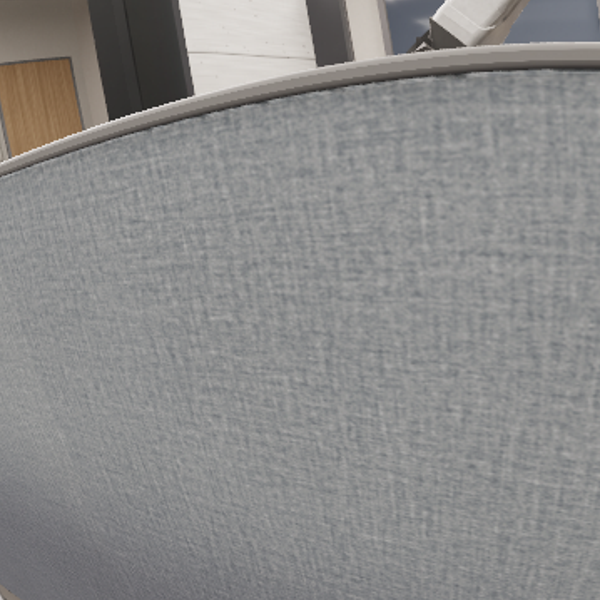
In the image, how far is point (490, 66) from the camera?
178 millimetres

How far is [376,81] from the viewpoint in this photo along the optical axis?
203mm

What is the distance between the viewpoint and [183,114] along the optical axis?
0.25m

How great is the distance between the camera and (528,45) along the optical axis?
0.555ft

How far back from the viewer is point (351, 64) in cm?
20.4

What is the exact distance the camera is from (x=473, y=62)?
181 millimetres

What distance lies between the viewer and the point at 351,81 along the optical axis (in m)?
0.21

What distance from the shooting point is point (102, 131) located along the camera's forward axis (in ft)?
0.92
